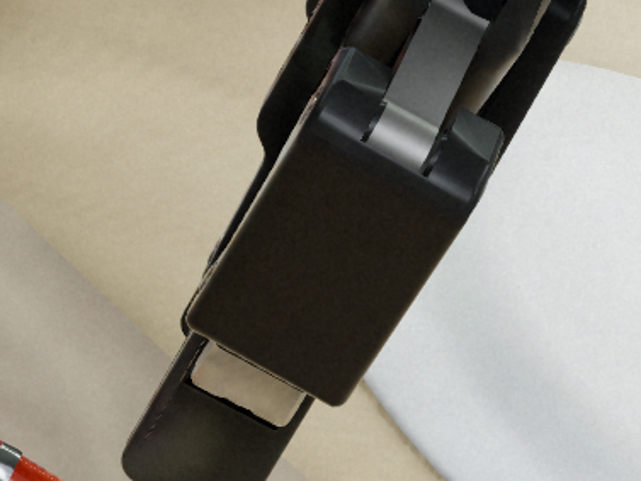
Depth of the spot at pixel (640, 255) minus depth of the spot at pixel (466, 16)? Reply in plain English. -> The additional distance from the camera to the spot at pixel (640, 255), beyond the spot at pixel (466, 16), is 236 millimetres.
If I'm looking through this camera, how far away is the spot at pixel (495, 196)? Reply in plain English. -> Seen from the camera, the spot at pixel (495, 196) lies at a depth of 988 millimetres.
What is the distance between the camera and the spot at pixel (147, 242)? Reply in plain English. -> The image puts the spot at pixel (147, 242) at a depth of 941 millimetres.
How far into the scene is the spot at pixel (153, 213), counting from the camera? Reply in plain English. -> The z-distance from the camera to the spot at pixel (153, 213) is 950 millimetres.
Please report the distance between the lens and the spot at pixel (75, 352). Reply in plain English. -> From where the picture was taken, the spot at pixel (75, 352) is about 892 millimetres away.
